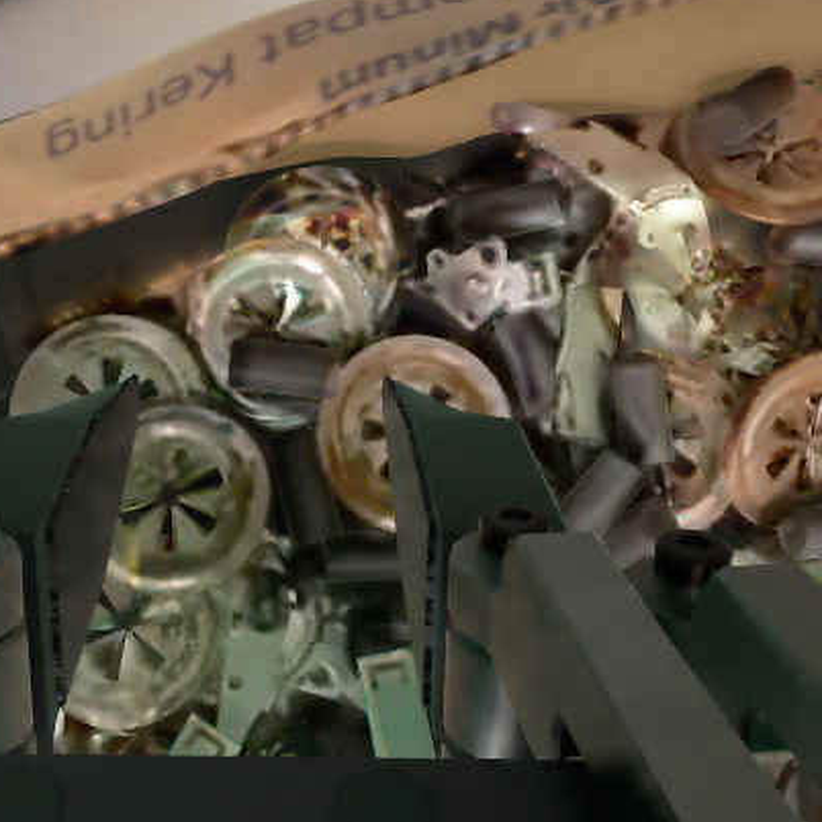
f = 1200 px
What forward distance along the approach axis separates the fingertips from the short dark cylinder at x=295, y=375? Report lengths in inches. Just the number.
2.4
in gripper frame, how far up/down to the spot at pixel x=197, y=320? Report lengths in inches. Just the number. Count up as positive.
-0.5
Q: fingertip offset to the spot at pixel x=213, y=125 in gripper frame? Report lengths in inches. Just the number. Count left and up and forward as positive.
[+0.3, +1.3, +0.7]
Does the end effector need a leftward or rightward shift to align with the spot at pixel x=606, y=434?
right
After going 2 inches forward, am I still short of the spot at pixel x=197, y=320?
yes
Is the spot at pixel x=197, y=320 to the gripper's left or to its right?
left
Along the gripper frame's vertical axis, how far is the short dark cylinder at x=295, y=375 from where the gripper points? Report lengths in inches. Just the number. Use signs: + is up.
-0.7
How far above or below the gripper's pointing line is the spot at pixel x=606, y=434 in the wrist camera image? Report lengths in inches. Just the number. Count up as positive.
-1.3
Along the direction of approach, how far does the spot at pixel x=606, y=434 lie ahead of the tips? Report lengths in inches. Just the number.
2.5
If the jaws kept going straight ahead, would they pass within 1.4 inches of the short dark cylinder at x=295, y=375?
yes
